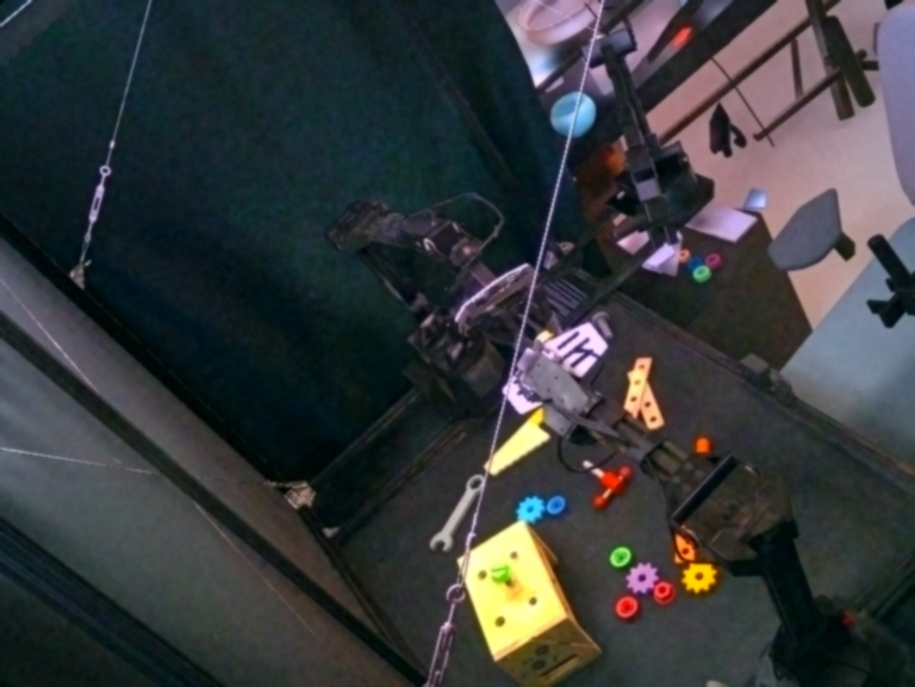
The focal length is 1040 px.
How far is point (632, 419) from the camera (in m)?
1.169
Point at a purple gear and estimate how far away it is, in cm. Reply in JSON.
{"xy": [651, 574], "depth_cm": 160.7}
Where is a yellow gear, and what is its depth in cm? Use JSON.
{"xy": [691, 577], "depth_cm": 156.8}
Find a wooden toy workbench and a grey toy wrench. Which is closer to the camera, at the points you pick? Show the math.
Wooden toy workbench: at (524, 654), depth ≈ 151.3 cm
Grey toy wrench: at (447, 539), depth ≈ 186.6 cm
Comparison: 151.3 < 186.6
Answer: wooden toy workbench
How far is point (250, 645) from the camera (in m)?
1.024
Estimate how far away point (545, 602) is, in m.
1.526
